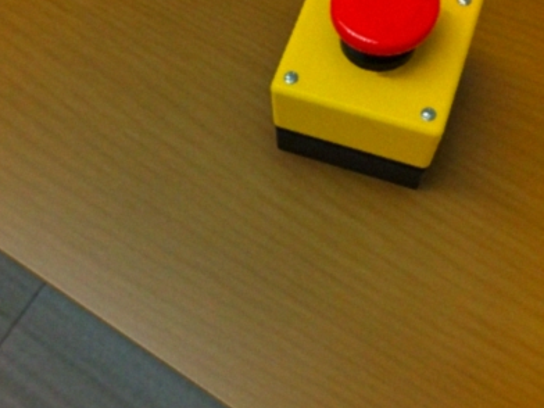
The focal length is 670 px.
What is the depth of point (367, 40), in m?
0.237
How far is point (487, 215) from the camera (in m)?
0.292
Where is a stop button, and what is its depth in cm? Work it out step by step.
Position in the image: (372, 63)
Edges: (290, 39), (456, 90)
Apparent size = sqrt((456 - 290)^2 + (90 - 39)^2) = 174 px
Physical size ≈ 6.7 cm
Distance = focal length * physical size / apparent size = 670 * 6.7 / 174 = 25.8 cm
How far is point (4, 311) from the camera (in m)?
1.085
